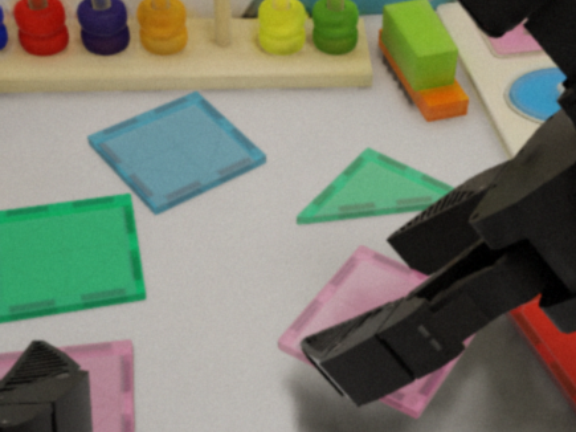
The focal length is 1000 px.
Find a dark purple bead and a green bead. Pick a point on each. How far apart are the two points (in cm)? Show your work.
Dark purple bead: pixel (101, 47), depth ≈ 62.4 cm
Green bead: pixel (346, 25), depth ≈ 63.6 cm
Difference in the image plane ≈ 15.2 cm
Depth difference = 63.6 - 62.4 = 1.2 cm
Total distance = √(difference in the image plane² + depth difference²) = √(15.2² + 1.2²) = 15.2 cm
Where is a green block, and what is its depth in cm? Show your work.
Pixel: (421, 60)
Edge pixels: (394, 60), (444, 28)
Span in pixels = √((444 - 394)² + (60 - 28)²) = 59 px
Real span ≈ 3.9 cm
Depth = focal length · real span / span in pixels = 1000 · 3.9 / 59 = 66.1 cm
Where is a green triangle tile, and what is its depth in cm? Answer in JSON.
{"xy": [350, 198], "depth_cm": 57.1}
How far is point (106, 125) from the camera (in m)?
0.604
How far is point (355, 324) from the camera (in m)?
0.413
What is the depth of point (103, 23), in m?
0.612
